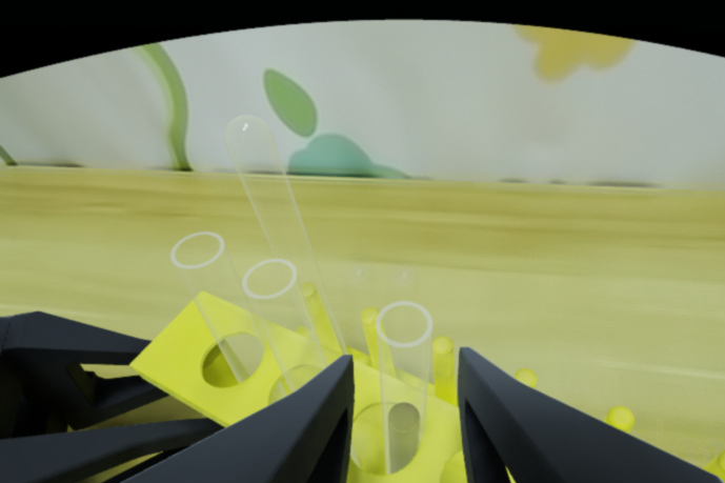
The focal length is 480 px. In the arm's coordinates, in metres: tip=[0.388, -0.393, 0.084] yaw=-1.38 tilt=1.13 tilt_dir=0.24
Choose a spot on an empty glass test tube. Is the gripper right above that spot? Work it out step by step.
Empty glass test tube: pixel (274, 282)
Going straight down, the gripper lands at: (411, 405)
Offset right in the image: about -0.035 m
Offset up in the image: about 0.022 m
Image right, in the arm's axes = (cos(yaw), sin(yaw)) = (cos(-1.38), sin(-1.38)) = (0.190, -0.982)
Image up, in the arm's axes = (-sin(yaw), cos(yaw)) = (0.982, 0.190)
Move = offset right * image right + offset up * image up = -0.035 * (0.190, -0.982) + 0.022 * (0.982, 0.190) = (0.015, 0.039) m
New position = tip + move = (0.388, -0.393) + (0.015, 0.039) = (0.403, -0.354) m
Distance to move = sqrt(0.015^2 + 0.039^2) = 0.042 m
Lined up (within 0.02 m)? 0.042 >= 0.02, so no
